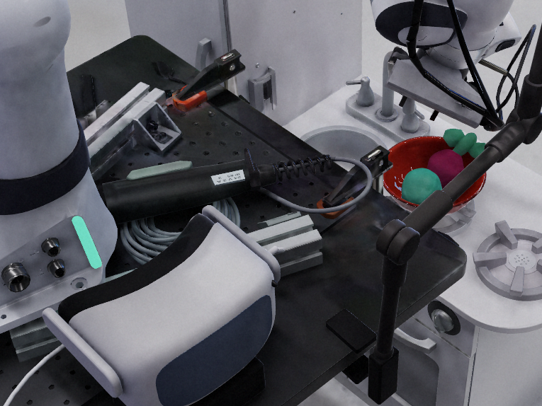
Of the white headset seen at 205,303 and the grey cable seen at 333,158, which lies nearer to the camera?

The white headset.

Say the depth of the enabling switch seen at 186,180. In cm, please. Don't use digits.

One hundred nineteen centimetres.

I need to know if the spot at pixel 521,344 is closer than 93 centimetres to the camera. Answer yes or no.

No.

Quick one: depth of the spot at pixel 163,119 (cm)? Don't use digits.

One hundred thirty-one centimetres.

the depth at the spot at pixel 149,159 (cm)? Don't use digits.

One hundred twenty-nine centimetres.

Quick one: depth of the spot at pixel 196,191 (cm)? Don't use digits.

One hundred nineteen centimetres.

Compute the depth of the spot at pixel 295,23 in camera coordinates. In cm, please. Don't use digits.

One hundred seventy centimetres.

